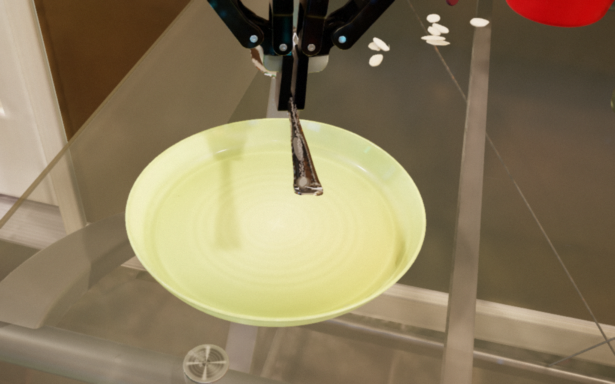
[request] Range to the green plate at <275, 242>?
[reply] 43.2 cm
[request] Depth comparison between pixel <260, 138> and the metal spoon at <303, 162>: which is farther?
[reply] Pixel <260, 138>
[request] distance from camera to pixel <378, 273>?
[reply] 41.6 cm
